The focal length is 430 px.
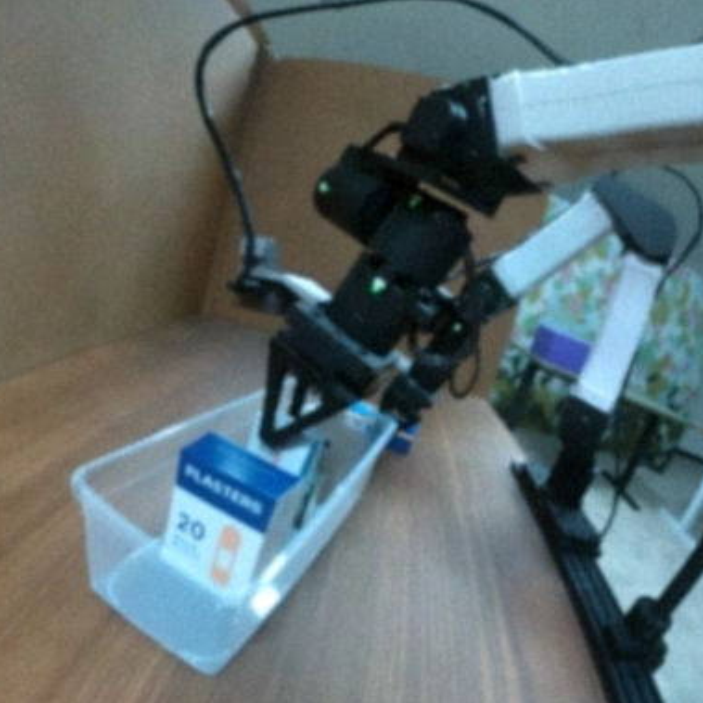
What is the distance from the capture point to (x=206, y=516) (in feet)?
0.86

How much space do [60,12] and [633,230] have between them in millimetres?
722

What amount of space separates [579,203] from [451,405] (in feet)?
1.83

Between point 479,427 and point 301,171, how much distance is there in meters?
0.71

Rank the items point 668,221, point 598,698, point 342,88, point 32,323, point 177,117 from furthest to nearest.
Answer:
point 342,88 → point 177,117 → point 32,323 → point 668,221 → point 598,698

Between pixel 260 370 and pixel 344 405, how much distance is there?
0.55 m

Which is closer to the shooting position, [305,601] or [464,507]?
[305,601]

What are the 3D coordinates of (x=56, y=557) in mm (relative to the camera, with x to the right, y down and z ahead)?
(-212, 151, 238)

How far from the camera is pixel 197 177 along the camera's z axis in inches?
33.53

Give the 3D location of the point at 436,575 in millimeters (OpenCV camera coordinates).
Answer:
(89, 210, 372)

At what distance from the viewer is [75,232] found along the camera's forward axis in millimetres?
511

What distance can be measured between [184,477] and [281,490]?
0.07 meters

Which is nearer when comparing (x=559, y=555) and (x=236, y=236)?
(x=559, y=555)

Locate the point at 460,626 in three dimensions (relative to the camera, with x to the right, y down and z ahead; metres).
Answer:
(0.104, 0.229, 0.312)

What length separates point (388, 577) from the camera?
35.2 centimetres

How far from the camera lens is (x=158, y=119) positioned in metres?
0.63

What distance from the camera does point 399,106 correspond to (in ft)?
3.08

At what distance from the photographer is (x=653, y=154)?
17.6 cm

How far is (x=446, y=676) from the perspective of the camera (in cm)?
25.5

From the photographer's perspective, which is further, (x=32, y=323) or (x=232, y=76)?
(x=232, y=76)

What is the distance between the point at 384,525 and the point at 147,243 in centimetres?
64.5

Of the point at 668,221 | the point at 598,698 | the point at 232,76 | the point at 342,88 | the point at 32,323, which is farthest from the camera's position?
the point at 342,88

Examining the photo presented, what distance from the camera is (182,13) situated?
558 mm
